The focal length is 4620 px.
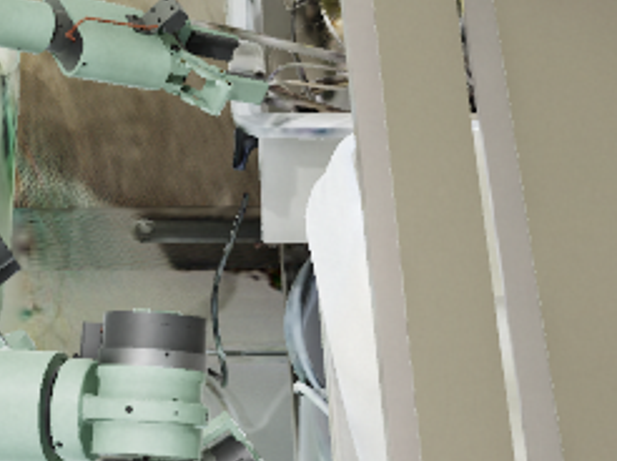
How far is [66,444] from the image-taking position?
3703mm

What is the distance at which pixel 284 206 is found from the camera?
170.43 inches

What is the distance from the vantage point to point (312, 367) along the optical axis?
443.5 cm

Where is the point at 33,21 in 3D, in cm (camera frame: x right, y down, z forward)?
(-24.1, -18.4, 405.6)

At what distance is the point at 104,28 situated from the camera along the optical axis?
4.09 meters

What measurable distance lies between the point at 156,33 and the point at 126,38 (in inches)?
1.87

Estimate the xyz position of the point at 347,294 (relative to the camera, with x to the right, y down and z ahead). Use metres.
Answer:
(0.034, 0.055, 3.984)

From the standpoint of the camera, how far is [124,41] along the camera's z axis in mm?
4091

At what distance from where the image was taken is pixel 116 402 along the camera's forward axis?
3.68 m

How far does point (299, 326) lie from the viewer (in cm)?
447.5

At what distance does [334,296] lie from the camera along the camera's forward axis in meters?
4.00

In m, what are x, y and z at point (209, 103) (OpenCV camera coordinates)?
(-0.089, -0.113, 4.140)

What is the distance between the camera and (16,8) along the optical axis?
4049 millimetres
